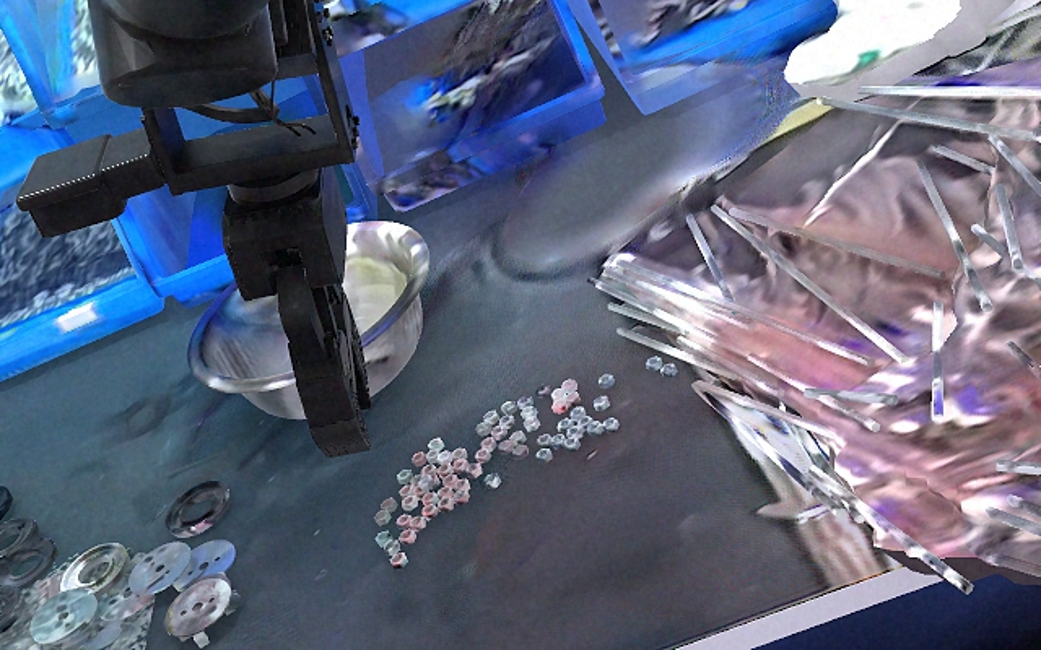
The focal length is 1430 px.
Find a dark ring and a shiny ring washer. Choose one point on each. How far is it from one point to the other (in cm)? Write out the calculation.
Dark ring: at (192, 496), depth ≈ 97.8 cm
Shiny ring washer: at (117, 551), depth ≈ 95.1 cm
Offset across the image ≈ 5.5 cm
Depth offset = 97.8 - 95.1 = 2.7 cm
Total distance = √(offset across the image² + depth offset²) = √(5.5² + 2.7²) = 6.1 cm
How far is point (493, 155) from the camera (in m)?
1.18
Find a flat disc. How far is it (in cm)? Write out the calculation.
Location: (191, 618)
Edge pixels: (171, 635), (224, 581)
Span in the image = √((224 - 171)² + (635 - 581)²) = 76 px
True span ≈ 4.4 cm
Distance = focal length × true span / span in the image = 1430 × 4.4 / 76 = 82.8 cm
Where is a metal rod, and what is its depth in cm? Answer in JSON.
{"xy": [1035, 187], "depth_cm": 82.5}
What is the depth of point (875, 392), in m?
0.74
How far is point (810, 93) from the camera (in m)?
1.08
